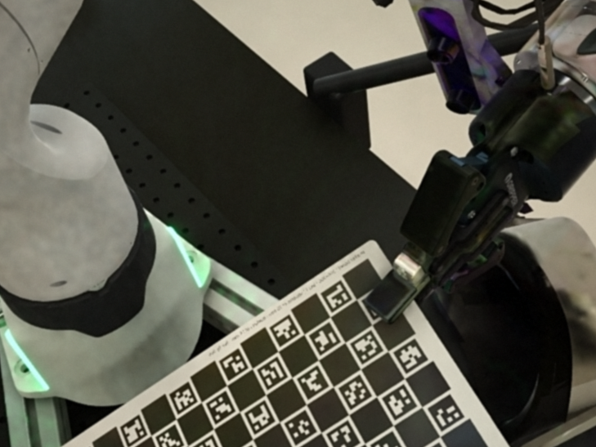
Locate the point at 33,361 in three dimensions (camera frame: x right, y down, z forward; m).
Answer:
(-0.200, 0.105, 0.676)

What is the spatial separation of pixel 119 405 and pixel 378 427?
304 millimetres

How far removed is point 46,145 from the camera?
0.527 meters

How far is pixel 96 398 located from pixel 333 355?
0.239 m

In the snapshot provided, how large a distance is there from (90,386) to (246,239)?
21.6cm

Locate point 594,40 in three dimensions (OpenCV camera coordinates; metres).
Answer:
(0.172, -0.106, 0.520)

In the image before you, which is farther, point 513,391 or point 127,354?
point 513,391

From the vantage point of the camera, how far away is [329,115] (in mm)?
929

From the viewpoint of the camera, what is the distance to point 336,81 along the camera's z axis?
886mm

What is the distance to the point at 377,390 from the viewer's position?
53.7 cm

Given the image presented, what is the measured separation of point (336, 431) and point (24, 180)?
23.2 cm

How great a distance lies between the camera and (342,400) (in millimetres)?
542

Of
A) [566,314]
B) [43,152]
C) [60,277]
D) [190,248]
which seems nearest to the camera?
[43,152]

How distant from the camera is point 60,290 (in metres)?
0.592

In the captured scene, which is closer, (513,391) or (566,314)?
(566,314)

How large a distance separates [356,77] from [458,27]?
0.314 metres

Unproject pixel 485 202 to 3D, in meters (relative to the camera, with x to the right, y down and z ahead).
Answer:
(0.114, -0.013, 0.544)

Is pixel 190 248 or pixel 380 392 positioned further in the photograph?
pixel 190 248

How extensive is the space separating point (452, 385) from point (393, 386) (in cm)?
3.5

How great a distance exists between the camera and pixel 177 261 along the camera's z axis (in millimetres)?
698

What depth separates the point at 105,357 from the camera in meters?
0.666

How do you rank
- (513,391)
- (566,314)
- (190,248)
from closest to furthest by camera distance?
(566,314)
(513,391)
(190,248)

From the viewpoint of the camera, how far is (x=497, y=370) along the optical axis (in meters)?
0.735
